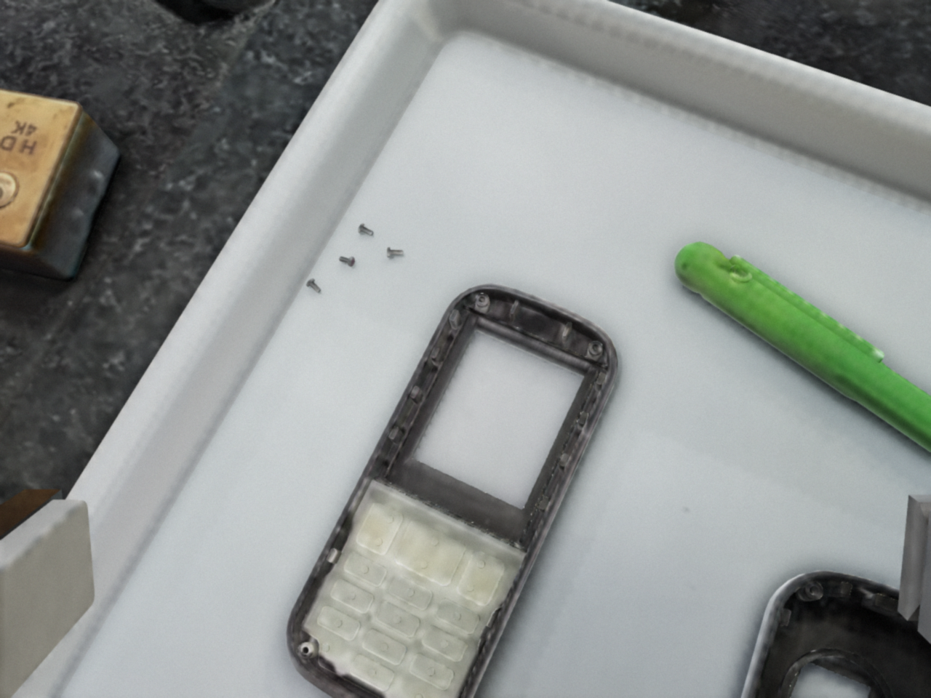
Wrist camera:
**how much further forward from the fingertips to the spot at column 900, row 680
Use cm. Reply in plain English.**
To be level with the spot at column 900, row 680, the gripper must still advance 9.5 centimetres.

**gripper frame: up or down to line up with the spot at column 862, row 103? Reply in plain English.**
To aim directly at the spot at column 862, row 103, the end effector must shift, in its own frame, up.

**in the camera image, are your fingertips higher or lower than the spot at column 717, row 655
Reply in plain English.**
In the camera image, the fingertips appear higher than the spot at column 717, row 655.

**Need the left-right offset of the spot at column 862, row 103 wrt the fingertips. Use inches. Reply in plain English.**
Centering the tool tip on the spot at column 862, row 103 calls for a sideways translation of 3.7 inches to the right.

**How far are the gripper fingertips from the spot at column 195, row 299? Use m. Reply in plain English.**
From the fingertips, the distance to the spot at column 195, row 299 comes to 0.154 metres.

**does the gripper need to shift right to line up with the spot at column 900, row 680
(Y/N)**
Y

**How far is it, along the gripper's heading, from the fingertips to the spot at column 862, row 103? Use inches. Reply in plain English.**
The spot at column 862, row 103 lies ahead of the gripper tips, along the gripper axis, by 5.7 inches.

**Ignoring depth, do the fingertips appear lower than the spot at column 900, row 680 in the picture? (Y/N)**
N.

